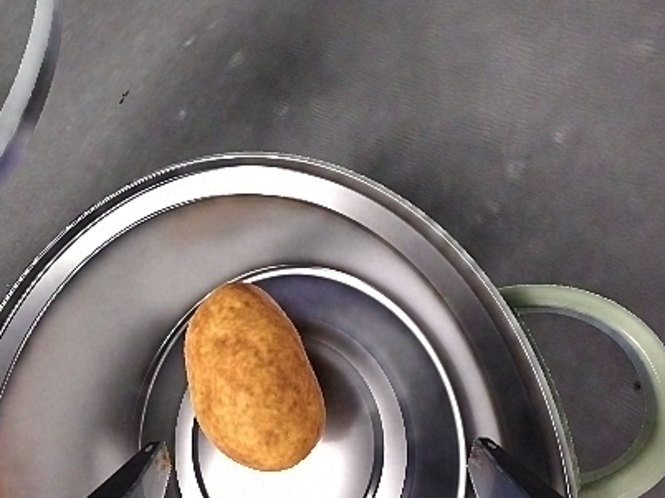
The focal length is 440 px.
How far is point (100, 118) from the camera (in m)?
0.429
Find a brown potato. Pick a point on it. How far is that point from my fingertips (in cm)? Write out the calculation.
Where the fingertips would meet: pixel (321, 455), depth ≈ 10.7 cm
Brown potato: pixel (242, 392), depth ≈ 19.1 cm
Ahead = object depth − fingertip depth = 19.1 − 10.7 = 8.4 cm
Right of the fingertips ≈ -3.1 cm
Down from the fingertips ≈ 1.2 cm
Total distance = √(ahead² + right² + down²) = √(8.4² + (-3.1)² + 1.2²) = 9.0 cm
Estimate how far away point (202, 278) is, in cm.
26.2
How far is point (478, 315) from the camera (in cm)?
13.9
